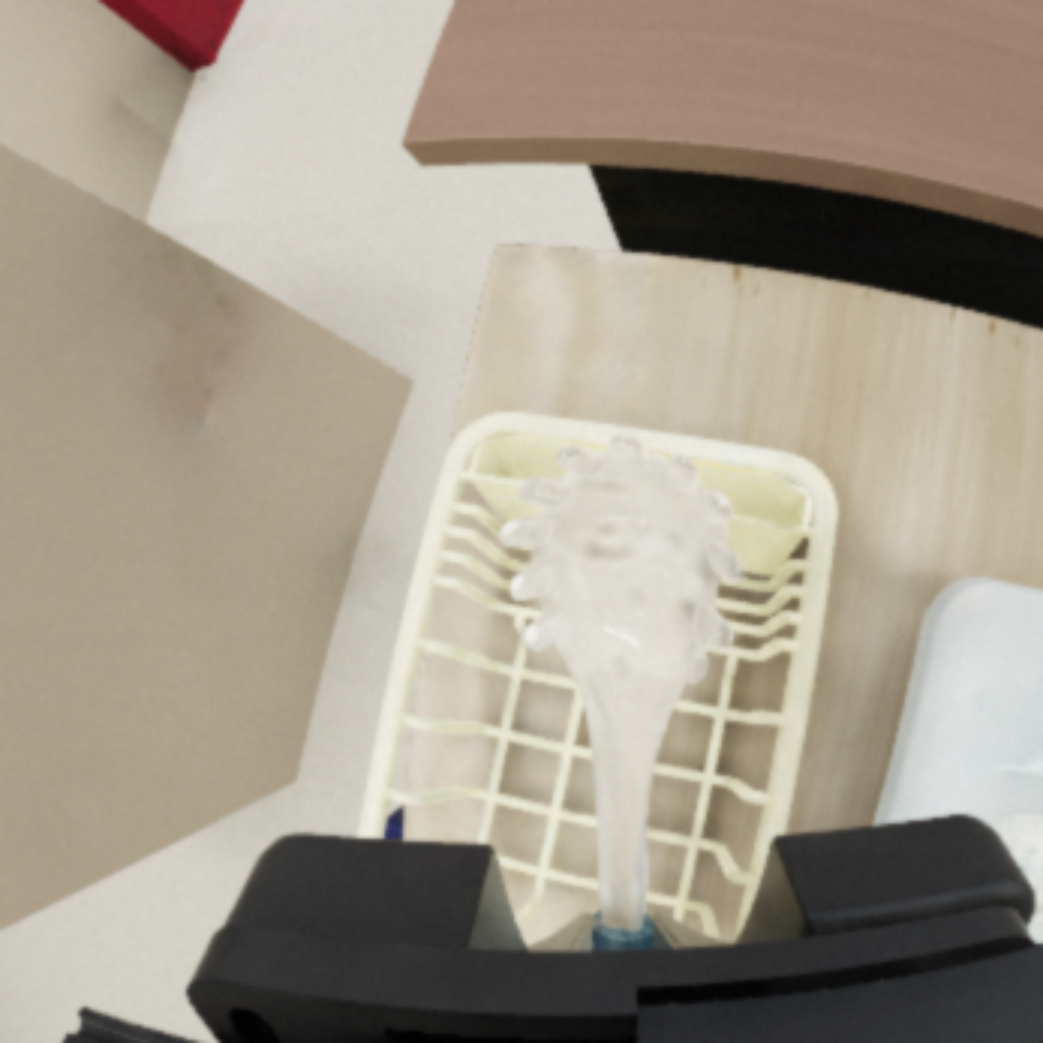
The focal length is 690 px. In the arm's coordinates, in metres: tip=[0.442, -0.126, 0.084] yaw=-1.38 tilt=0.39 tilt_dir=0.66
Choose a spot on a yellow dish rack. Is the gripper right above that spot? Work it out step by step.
Yellow dish rack: pixel (761, 473)
Where the gripper would land: (667, 775)
Error right in the picture ≈ 0.035 m
Error up in the picture ≈ 0.111 m
Picture right, in the arm's axes = (cos(yaw), sin(yaw)) = (cos(-1.38), sin(-1.38)) = (0.190, -0.982)
Picture up, in the arm's axes = (-sin(yaw), cos(yaw)) = (0.982, 0.190)
Move = error right × picture right + error up × picture up = 0.035 × (0.190, -0.982) + 0.111 × (0.982, 0.190) = (0.116, -0.013) m
New position = tip + move = (0.442, -0.126) + (0.116, -0.013) = (0.558, -0.139) m
Distance to move = √(0.116² + (-0.013)²) = 0.117 m
Lined up (within 0.02 m)? 0.117 ≥ 0.02, so no
